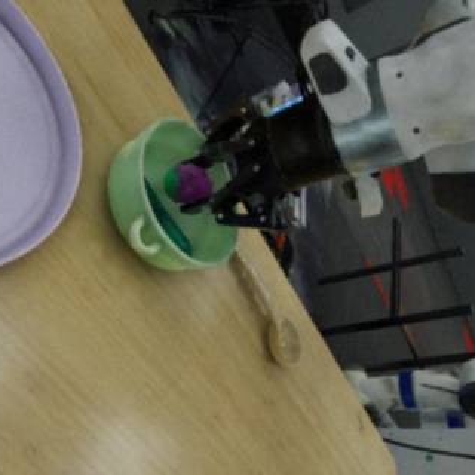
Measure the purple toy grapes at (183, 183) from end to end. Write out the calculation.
True size ≈ 5.2 cm
Edges: (163, 183), (213, 183)
Size in pixels = 213 − 163 = 50 px
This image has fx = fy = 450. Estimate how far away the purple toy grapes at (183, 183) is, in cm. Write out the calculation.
Distance = focal length × true size ÷ size in pixels = 450 × 5.2 ÷ 50 = 46.8 cm
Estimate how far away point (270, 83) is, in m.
0.998
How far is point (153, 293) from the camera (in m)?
0.443
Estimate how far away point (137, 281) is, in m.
0.427
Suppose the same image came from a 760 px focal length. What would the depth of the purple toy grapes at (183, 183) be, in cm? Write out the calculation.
Distance = focal length × true size ÷ size in pixels = 760 × 5.2 ÷ 50 = 79.0 cm
